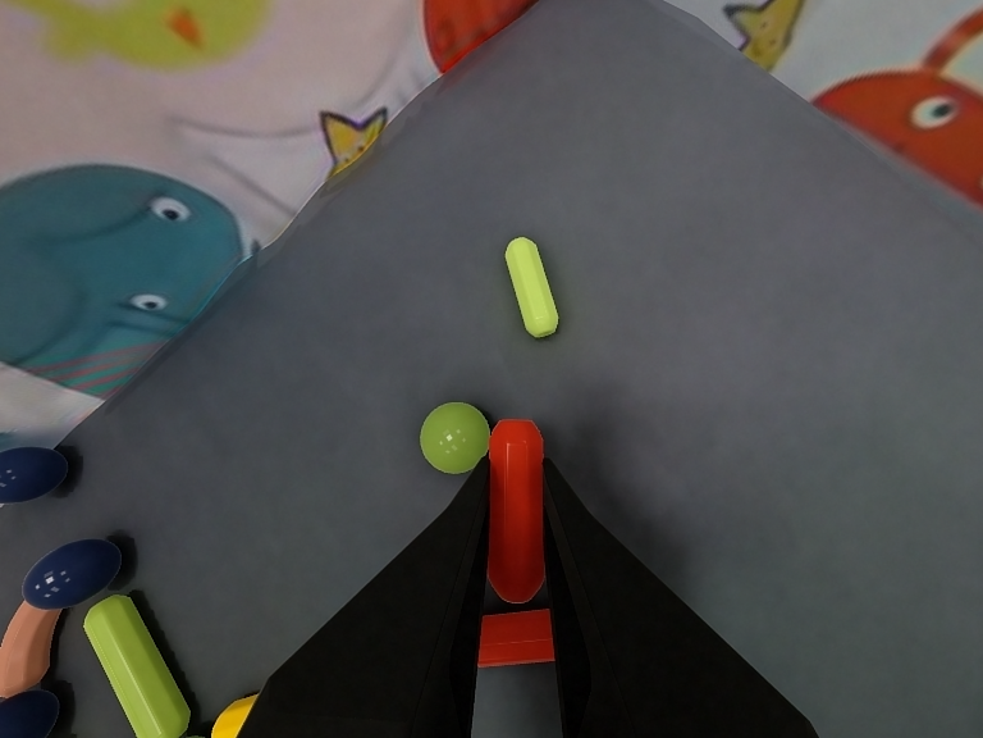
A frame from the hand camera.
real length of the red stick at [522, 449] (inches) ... 2
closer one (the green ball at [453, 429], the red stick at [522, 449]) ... red stick
